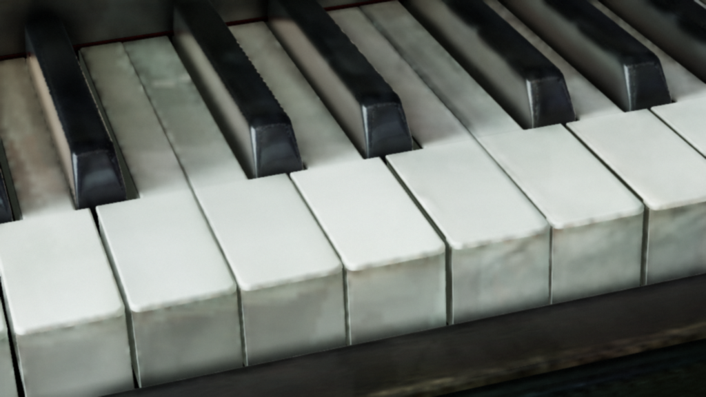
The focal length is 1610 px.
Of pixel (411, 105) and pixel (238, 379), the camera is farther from pixel (411, 105).
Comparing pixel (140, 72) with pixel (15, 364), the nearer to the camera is pixel (15, 364).
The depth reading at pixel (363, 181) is 377 mm.
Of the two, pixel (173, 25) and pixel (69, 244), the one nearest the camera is pixel (69, 244).
